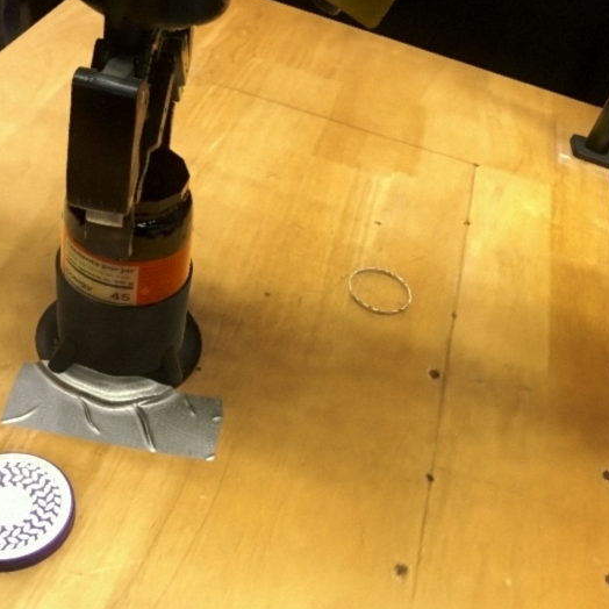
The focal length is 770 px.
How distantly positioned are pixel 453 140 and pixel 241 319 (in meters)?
0.36

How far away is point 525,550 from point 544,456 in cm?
7.9

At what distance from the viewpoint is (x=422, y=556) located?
43.5cm

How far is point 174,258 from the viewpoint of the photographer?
427 mm

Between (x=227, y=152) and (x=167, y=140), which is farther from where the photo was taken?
(x=227, y=152)

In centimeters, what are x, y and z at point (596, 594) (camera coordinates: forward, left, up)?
(44.3, -17.1, -16.9)

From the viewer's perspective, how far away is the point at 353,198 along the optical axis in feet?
2.23

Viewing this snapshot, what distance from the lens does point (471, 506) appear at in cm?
46.9

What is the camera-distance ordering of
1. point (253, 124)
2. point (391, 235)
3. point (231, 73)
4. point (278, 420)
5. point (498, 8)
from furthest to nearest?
point (498, 8) → point (231, 73) → point (253, 124) → point (391, 235) → point (278, 420)

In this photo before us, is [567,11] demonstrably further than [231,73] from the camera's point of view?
Yes

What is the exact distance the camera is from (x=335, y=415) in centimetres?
49.7

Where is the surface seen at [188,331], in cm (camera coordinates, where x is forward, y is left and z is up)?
(51.3, 7.7, -1.8)

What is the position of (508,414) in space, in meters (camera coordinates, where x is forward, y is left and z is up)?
(0.533, -0.141, -0.076)

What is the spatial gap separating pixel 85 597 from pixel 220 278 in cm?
25.8

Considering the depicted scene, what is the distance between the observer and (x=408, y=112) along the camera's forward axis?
2.676ft

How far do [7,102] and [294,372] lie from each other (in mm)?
360

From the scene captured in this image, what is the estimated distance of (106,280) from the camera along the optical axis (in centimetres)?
42.0

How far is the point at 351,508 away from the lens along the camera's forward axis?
0.45 meters

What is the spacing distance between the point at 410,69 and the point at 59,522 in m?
0.67

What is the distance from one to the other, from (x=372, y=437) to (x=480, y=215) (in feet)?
0.96

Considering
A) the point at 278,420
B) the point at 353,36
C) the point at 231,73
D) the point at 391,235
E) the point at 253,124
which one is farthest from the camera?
the point at 353,36

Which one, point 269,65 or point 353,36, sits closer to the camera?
point 269,65

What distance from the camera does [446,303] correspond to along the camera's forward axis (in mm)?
605
